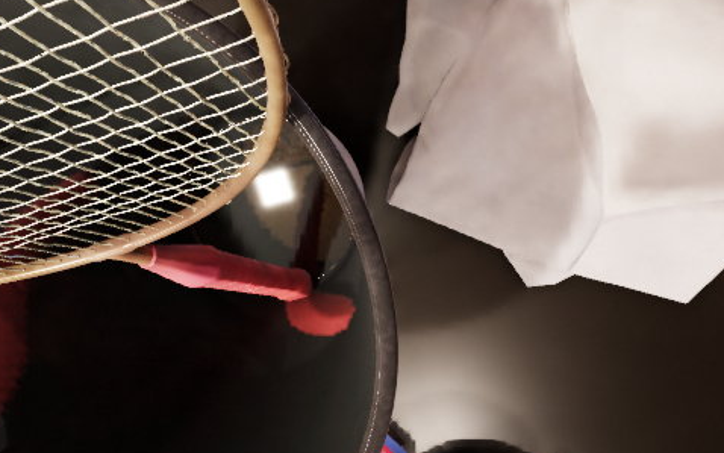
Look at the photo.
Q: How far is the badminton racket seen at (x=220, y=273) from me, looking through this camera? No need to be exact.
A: Approximately 32 centimetres.
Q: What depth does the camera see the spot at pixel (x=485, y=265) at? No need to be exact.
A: It's 45 centimetres away.
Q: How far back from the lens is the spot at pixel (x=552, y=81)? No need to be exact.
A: The spot at pixel (x=552, y=81) sits about 37 centimetres away.
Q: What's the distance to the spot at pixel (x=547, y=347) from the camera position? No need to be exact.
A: Around 45 centimetres.
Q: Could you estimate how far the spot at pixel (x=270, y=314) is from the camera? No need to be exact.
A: Maybe 45 centimetres.
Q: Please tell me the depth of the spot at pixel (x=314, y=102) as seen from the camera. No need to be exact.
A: Roughly 44 centimetres from the viewpoint.
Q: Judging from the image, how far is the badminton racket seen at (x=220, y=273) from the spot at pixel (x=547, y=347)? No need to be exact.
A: approx 30 centimetres
